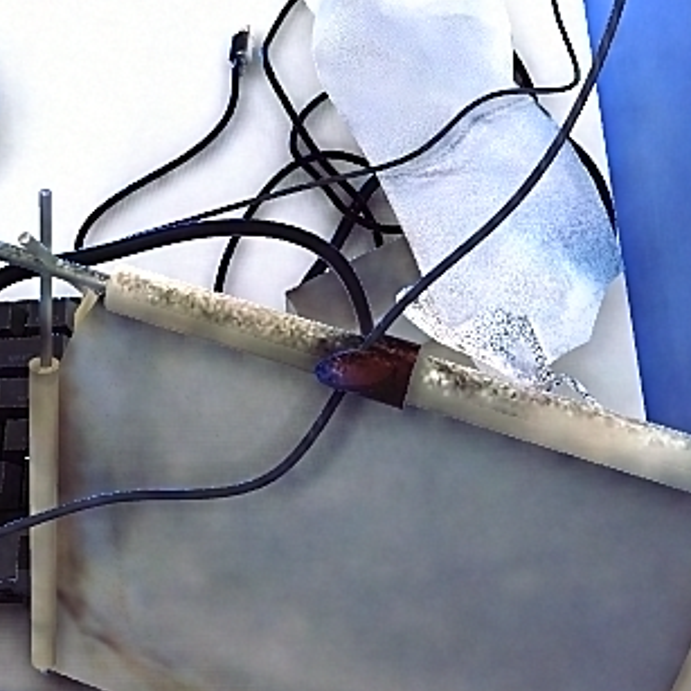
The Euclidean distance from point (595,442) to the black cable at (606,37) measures 11.1 cm.
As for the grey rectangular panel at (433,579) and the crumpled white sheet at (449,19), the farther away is the crumpled white sheet.
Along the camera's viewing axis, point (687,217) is 38.4 cm out.
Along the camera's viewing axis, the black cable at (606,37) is 27.1 cm out.
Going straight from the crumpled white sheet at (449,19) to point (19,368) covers 27.4 cm.
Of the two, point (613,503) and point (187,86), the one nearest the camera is point (613,503).
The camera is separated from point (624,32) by 47.3 cm.
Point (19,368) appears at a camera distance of 39.0 cm.
